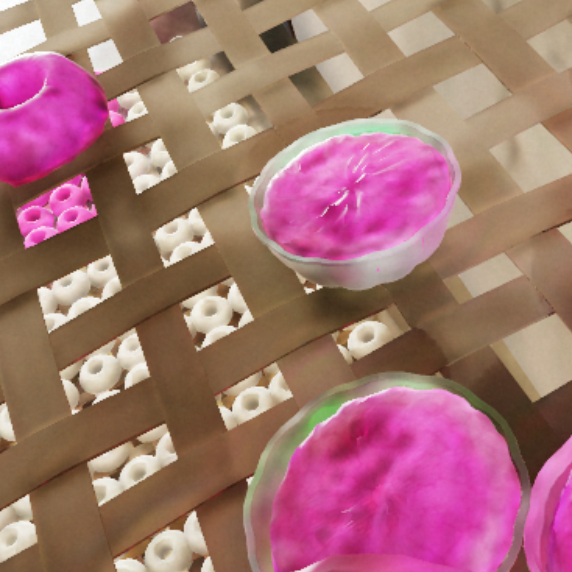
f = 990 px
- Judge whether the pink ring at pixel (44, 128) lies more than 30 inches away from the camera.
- No
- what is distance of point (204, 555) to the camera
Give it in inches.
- 42.1 inches
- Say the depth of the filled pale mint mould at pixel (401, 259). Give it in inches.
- 10.9 inches
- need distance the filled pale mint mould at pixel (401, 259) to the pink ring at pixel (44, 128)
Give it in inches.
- 6.2 inches
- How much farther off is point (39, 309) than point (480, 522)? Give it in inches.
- 4.8 inches
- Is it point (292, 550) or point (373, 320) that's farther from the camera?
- Point (373, 320)
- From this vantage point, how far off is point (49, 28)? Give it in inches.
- 17.7 inches
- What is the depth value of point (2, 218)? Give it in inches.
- 14.5 inches
